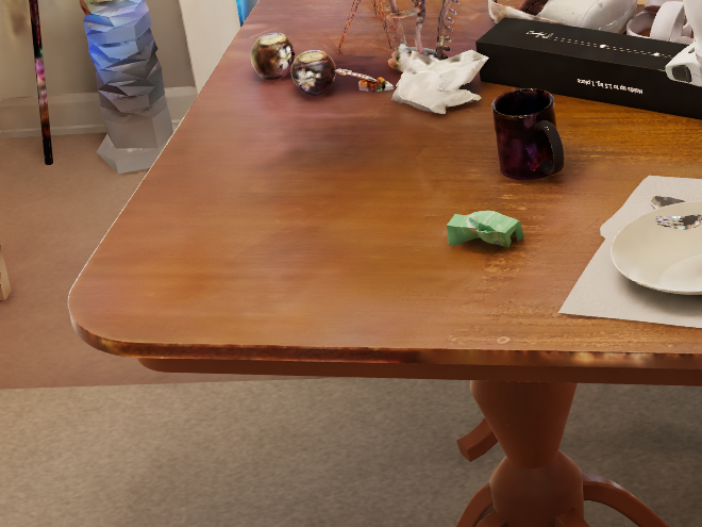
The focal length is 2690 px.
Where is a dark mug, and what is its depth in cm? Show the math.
Pixel: (528, 158)
Edge pixels: (522, 89), (534, 179)
Span in the image = √((534 - 522)² + (179 - 89)²) = 91 px
Real span ≈ 12.3 cm
Distance = focal length × real span / span in the image = 2690 × 12.3 / 91 = 363.6 cm
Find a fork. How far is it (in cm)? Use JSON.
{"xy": [688, 223], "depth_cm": 325.0}
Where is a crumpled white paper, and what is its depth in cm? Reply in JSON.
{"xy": [434, 86], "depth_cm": 375.7}
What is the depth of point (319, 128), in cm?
374.7
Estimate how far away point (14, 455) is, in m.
4.596
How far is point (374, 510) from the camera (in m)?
4.302
